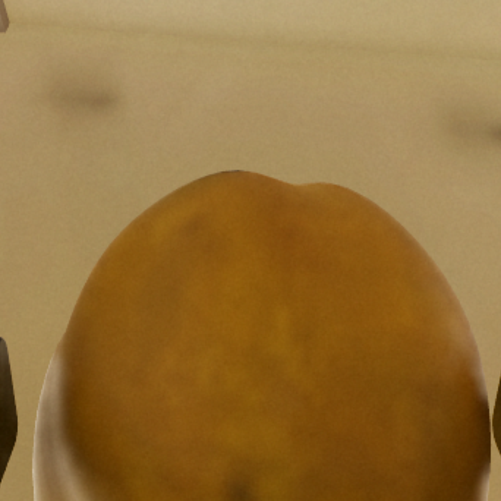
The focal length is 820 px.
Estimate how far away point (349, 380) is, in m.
0.115
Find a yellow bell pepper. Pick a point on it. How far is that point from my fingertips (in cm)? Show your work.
Where the fingertips would meet: pixel (255, 342), depth: about 15.5 cm
Yellow bell pepper: pixel (309, 473), depth: about 10.9 cm
Forward = object depth - fingertip depth = 10.9 - 15.5 = -4.6 cm
Right of the fingertips: about 0.6 cm
Down from the fingertips: about 1.3 cm
Straight-line distance = sqrt(forward^2 + right^2 + down^2) = sqrt((-4.6)^2 + 0.6^2 + 1.3^2) = 4.8 cm
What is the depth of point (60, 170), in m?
0.232
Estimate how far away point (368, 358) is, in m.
0.118
